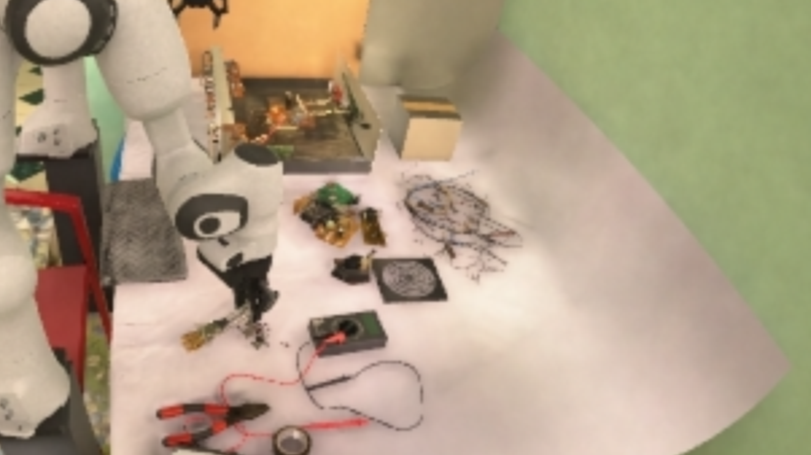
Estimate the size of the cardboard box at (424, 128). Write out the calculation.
Real size ≈ 18.2 cm
Edge pixels: (391, 125), (457, 131)
Apparent size = √((457 − 391)² + (131 − 125)²) = 66 px
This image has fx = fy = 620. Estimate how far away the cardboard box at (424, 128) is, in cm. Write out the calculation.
Distance = focal length × real size ÷ apparent size = 620 × 18.2 ÷ 66 = 171.0 cm
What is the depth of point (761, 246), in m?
1.02
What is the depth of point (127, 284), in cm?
116.4
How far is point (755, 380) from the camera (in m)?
1.03
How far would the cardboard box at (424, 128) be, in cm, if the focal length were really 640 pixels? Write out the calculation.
Distance = focal length × real size ÷ apparent size = 640 × 18.2 ÷ 66 = 176.5 cm
